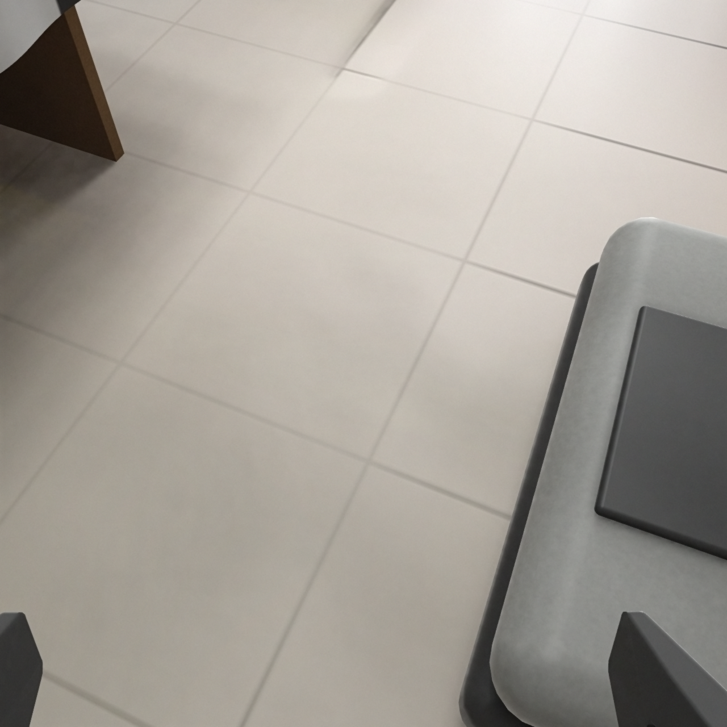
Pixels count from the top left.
### How far off is the spot at pixel <594, 569> from whoever took this picture?
~48.6 centimetres

### Sideways, where's the spot at pixel <594, 569> compared to the fingertips?
Right 16.2 centimetres

### Give the depth of the spot at pixel <604, 647> relative to the camera.
~45.8 centimetres

### fingertips to the spot at pixel <552, 618> under 20 centimetres? (Y/N)
N

### need to line the fingers up with the spot at pixel <604, 647>, which way, left or right?
Right

